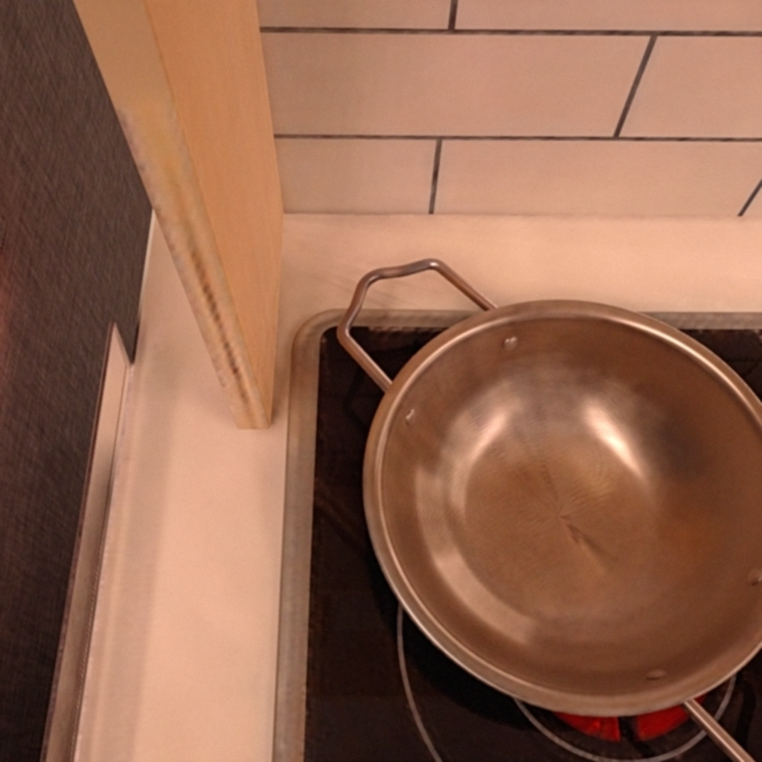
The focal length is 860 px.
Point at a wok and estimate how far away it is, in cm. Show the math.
Pixel: (586, 442)
Endpoints: (506, 694), (609, 305)
Size in the image = sqrt((609 - 506)**2 + (694 - 305)**2) = 402 px
Actual size ~ 9.9 cm
Depth = focal length * actual size / size in the image = 860 * 9.9 / 402 = 21.2 cm
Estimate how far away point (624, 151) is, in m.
0.24
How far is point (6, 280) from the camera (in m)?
0.36
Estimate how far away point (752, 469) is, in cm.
20.7
